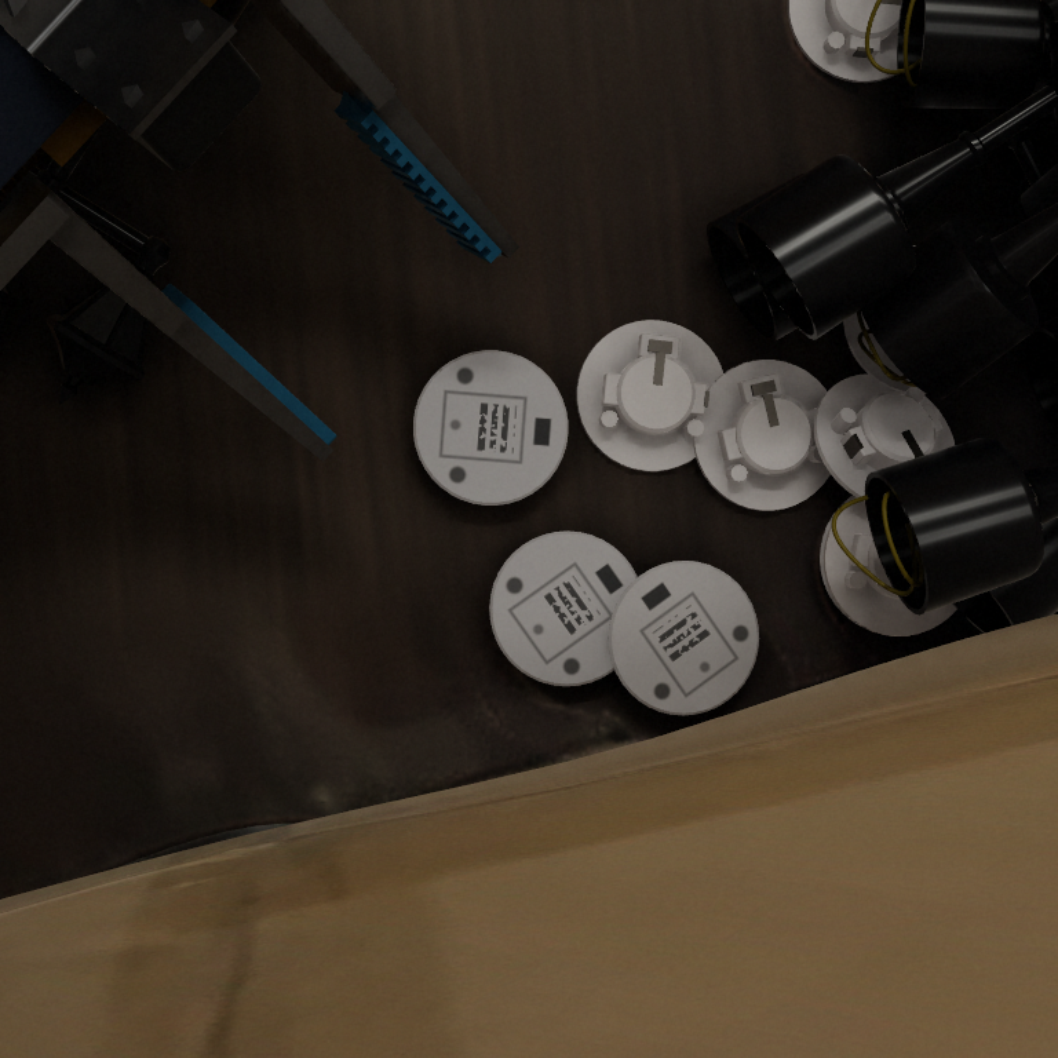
Input: How far into the scene is the loose white lid located at (670,660), counting from the camera?
Output: That's 48.0 cm.
Input: Length of the straight line joining the round white disc located at (482,427) and the loose white lid located at (670,660)?
Output: About 7.5 cm, straight-line.
Input: Please work out how wide the round white disc located at (482,427) is.
Output: I'd put it at 3.9 cm.
Input: Looking at the picture, what's the actual width of the loose white lid located at (670,660)?
Output: Somewhere near 3.9 cm.
Input: What is the depth value of the round white disc located at (482,427)?
Output: 47.8 cm from the camera.
